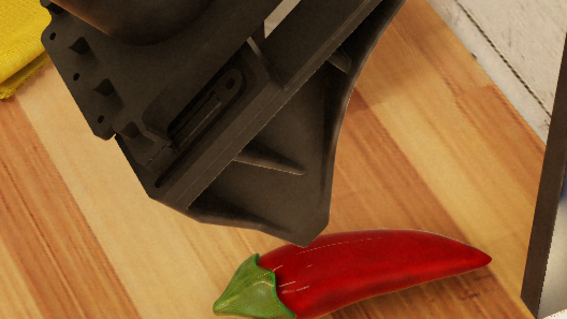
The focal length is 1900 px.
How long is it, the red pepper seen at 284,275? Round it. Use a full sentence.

The true length of the red pepper seen at 284,275, not its pixel size, is 3 in.

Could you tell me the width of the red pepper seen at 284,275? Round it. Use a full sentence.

The red pepper seen at 284,275 is approximately 1 in in width.

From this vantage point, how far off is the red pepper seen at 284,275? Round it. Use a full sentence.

The red pepper seen at 284,275 lies at roughly 25 in from the camera.

